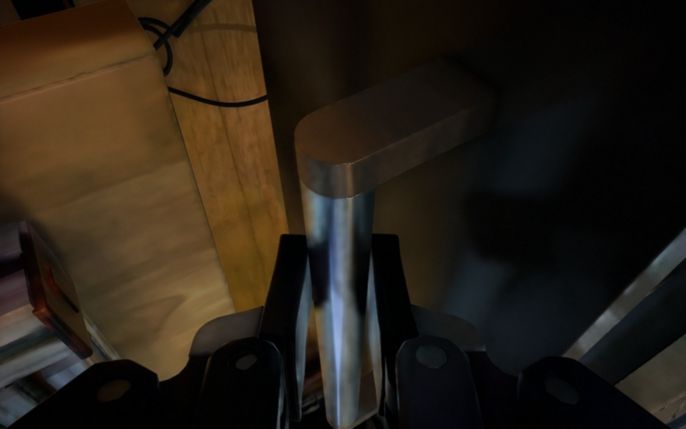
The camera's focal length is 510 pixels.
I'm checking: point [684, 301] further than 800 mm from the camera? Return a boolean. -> false
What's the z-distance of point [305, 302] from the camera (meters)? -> 0.11 m
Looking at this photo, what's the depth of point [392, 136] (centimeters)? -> 8 cm
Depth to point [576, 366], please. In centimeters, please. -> 8 cm
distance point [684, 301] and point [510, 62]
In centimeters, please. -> 41 cm
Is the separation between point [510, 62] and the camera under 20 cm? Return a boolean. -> true
